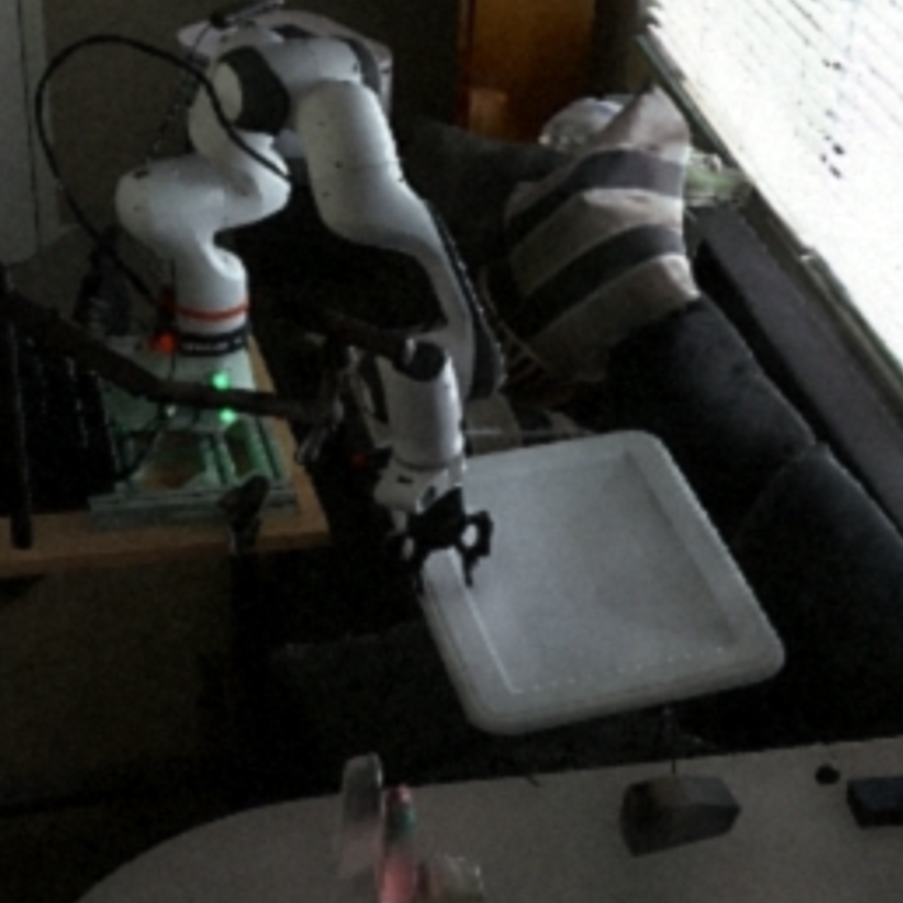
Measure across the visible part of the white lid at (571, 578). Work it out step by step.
Real size ≈ 41.7 cm
Edges: (423, 612), (724, 545)
Size in the image = sqrt((724 - 423)^2 + (612 - 545)^2) = 308 px
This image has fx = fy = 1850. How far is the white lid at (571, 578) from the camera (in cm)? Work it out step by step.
Depth = focal length * real size / size in the image = 1850 * 41.7 / 308 = 250.5 cm
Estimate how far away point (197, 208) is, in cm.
252.8
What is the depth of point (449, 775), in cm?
237.9
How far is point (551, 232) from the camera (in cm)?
326.9
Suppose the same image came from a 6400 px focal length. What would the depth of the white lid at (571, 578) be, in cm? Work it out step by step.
Depth = focal length * real size / size in the image = 6400 * 41.7 / 308 = 866.5 cm
